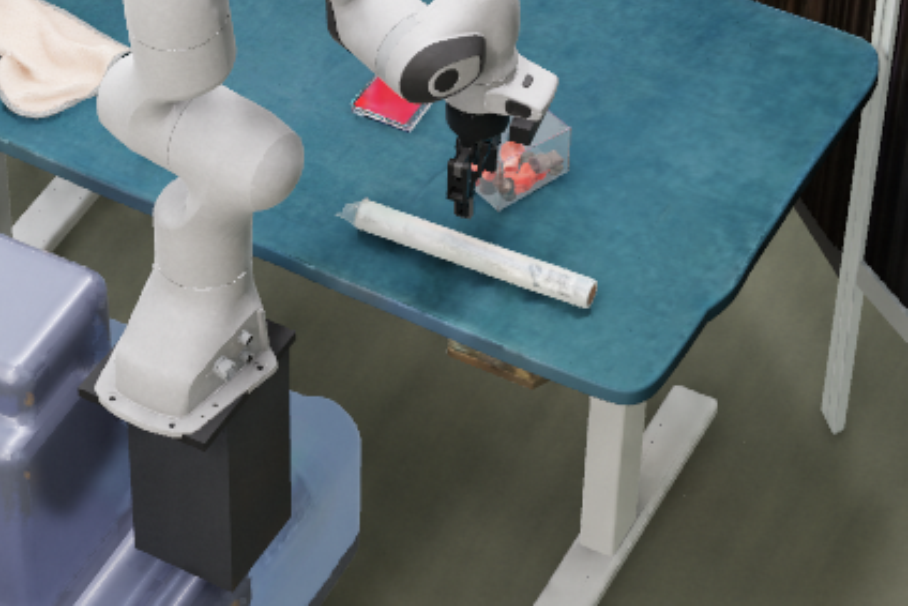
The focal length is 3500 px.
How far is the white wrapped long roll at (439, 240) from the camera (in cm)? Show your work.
True size ~ 32.6 cm
Edge pixels: (344, 206), (595, 296)
Size in the image = sqrt((595 - 344)**2 + (296 - 206)**2) = 267 px
Depth = focal length * true size / size in the image = 3500 * 32.6 / 267 = 427.3 cm
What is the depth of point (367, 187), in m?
4.26
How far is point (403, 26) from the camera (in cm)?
388.5
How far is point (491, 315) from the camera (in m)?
4.09
